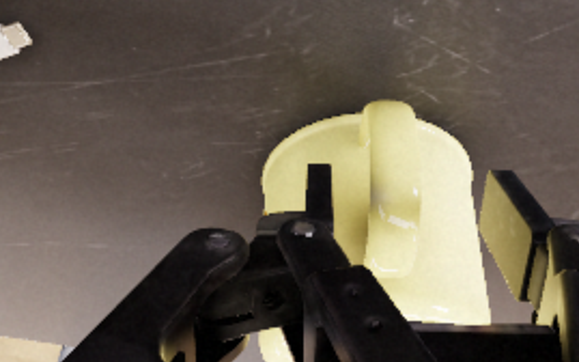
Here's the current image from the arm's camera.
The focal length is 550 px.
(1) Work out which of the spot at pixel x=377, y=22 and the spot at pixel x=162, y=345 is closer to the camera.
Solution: spot at pixel x=162, y=345
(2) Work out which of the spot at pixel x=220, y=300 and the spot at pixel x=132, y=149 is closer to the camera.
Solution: spot at pixel x=220, y=300
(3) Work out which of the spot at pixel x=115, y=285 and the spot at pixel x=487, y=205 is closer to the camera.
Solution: spot at pixel x=487, y=205
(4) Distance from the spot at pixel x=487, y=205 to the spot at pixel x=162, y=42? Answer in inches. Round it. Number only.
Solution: 5
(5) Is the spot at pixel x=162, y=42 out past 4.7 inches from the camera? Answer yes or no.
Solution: Yes.
